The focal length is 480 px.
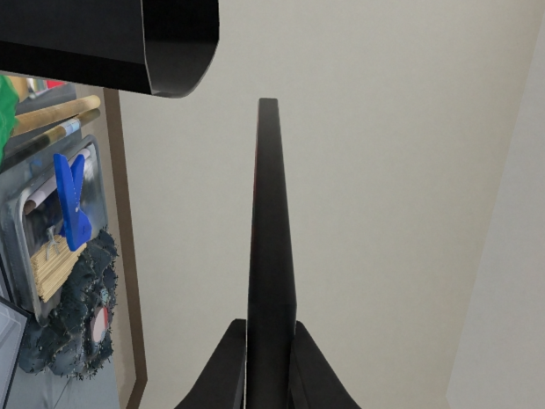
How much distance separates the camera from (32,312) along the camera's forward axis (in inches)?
27.52

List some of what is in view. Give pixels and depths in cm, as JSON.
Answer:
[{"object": "tray", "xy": [24, 242], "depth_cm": 62.7}, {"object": "black fringed decoration", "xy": [72, 320], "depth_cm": 75.4}]

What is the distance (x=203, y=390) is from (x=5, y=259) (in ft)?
2.234

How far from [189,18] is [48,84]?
20.95 inches

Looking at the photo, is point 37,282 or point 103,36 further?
point 37,282

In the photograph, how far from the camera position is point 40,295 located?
687 mm

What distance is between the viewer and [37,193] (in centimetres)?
67.4

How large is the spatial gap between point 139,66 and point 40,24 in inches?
0.97

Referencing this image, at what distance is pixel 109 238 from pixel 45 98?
0.300 metres

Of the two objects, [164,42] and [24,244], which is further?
[24,244]

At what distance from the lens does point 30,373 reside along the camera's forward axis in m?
0.721

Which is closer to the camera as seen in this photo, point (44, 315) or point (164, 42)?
point (164, 42)

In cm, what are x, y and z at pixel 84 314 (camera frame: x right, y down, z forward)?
(-31.2, 18.3, 77.7)

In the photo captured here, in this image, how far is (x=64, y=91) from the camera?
0.818m

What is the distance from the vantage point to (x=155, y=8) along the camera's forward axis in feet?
0.782

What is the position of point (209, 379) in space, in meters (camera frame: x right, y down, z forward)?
(-0.011, 0.030, 0.081)

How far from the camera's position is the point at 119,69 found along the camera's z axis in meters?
0.112

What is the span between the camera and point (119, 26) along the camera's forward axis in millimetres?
107
